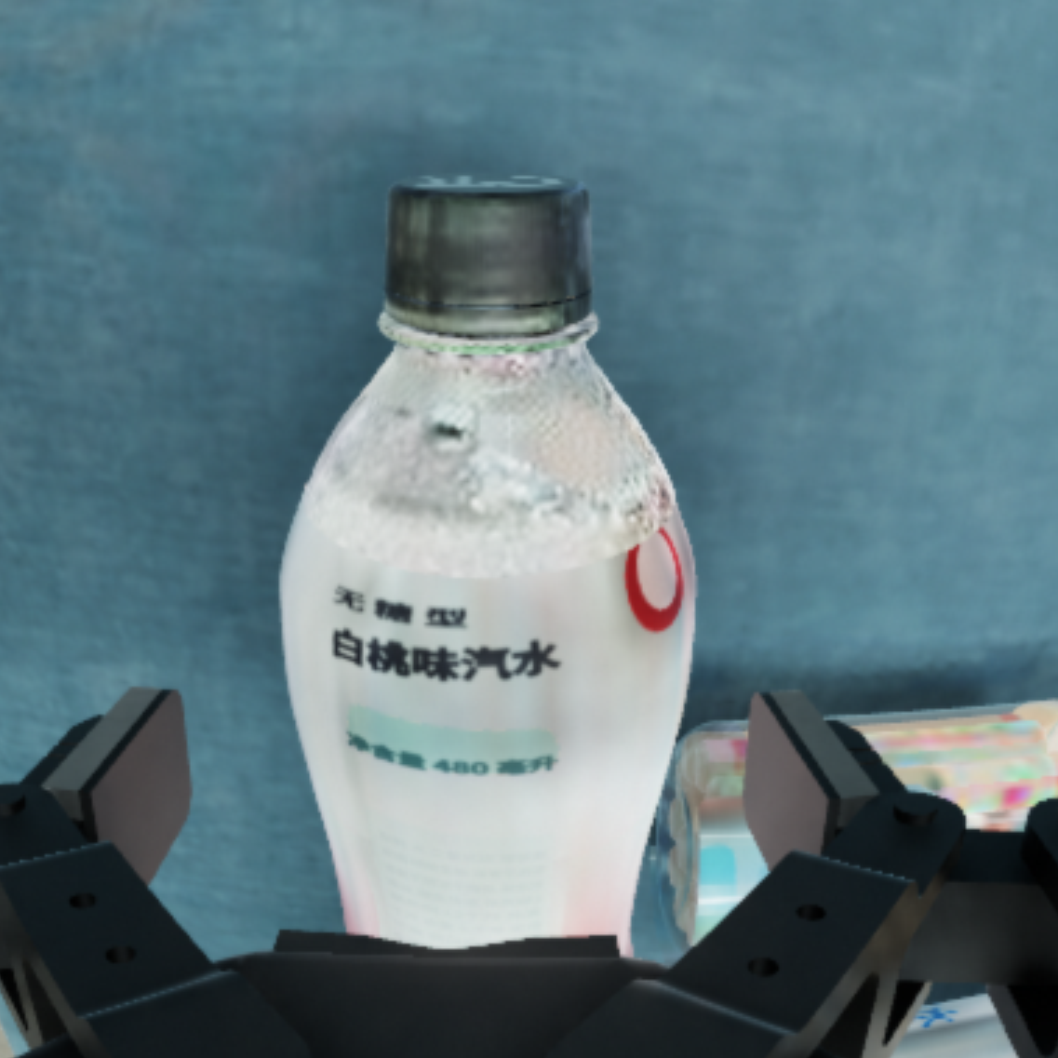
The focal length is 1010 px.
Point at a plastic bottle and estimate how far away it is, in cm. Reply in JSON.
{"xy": [436, 741], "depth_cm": 13.3}
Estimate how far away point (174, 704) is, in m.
0.138
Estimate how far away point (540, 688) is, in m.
0.131
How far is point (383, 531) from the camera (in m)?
0.134
